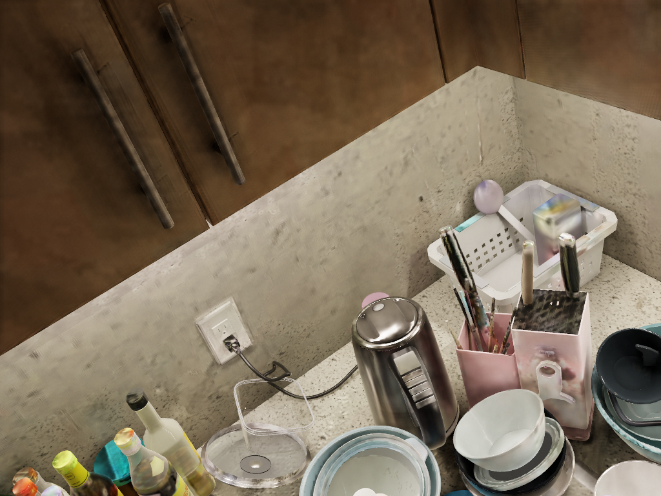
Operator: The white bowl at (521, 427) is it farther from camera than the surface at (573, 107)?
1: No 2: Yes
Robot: 1
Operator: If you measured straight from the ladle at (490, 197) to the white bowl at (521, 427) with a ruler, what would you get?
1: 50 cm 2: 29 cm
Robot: 1
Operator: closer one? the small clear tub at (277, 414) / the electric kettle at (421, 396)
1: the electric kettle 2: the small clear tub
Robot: 1
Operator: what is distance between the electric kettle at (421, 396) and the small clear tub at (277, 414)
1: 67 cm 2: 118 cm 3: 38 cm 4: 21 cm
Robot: 3
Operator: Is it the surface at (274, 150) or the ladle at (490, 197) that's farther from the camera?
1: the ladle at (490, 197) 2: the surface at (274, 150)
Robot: 1
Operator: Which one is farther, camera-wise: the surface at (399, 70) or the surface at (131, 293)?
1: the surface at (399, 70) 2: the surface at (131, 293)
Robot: 2
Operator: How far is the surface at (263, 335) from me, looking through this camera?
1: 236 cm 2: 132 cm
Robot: 2
